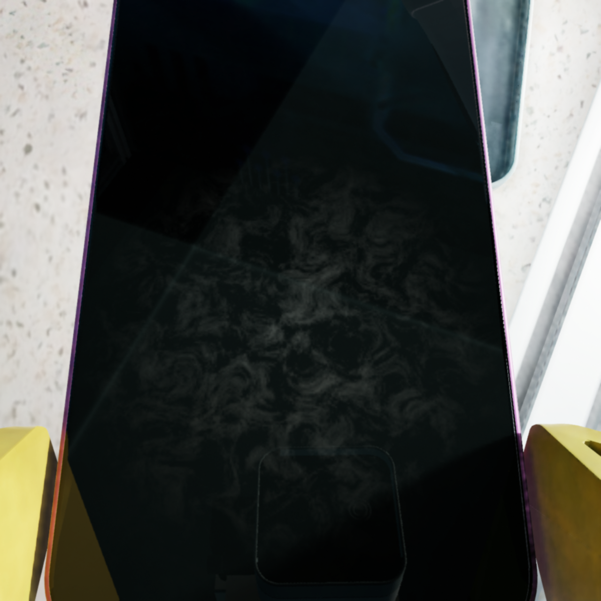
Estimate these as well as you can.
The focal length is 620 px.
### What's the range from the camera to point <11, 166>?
~23.8 cm

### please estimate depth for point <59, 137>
~24.0 cm

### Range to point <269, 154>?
~11.2 cm

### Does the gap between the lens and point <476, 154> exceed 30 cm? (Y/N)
N

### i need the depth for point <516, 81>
~24.1 cm

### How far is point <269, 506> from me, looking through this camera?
~9.2 cm

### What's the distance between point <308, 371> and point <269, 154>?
~4.0 cm

